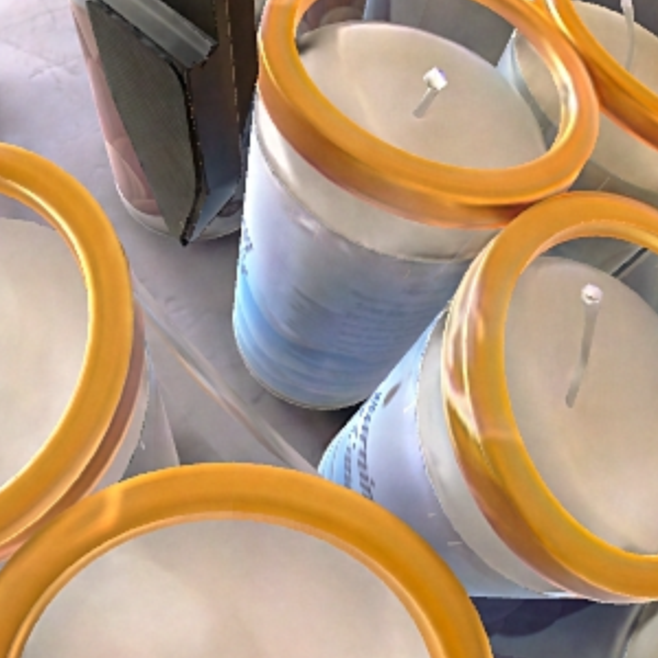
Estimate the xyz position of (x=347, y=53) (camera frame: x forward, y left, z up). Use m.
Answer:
(0.140, -0.006, 0.064)

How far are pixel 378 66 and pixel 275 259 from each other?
0.052 metres

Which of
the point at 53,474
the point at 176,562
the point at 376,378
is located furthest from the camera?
the point at 376,378

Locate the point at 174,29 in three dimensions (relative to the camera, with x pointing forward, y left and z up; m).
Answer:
(0.069, 0.018, 0.036)

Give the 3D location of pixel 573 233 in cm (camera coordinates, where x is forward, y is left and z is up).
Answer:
(10.5, -4.3, 1.6)

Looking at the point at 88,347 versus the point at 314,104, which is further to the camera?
the point at 314,104

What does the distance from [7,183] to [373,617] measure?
3.50 inches

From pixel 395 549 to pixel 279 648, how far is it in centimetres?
3.1

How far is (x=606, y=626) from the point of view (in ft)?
0.361

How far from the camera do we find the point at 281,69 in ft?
0.337

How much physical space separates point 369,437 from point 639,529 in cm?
6.3

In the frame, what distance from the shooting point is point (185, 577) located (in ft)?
0.299

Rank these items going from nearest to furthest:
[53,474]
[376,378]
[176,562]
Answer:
[53,474]
[176,562]
[376,378]

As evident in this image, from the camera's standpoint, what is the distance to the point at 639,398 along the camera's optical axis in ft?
0.401

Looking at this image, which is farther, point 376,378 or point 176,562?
point 376,378

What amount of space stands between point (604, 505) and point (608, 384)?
2.4 cm

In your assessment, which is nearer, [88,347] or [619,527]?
[88,347]

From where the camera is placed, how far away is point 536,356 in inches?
4.77

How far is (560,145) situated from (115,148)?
0.493 ft

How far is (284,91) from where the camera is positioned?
0.332 feet

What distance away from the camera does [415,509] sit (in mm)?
116

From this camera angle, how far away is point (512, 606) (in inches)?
6.23

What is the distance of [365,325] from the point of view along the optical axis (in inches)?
5.98
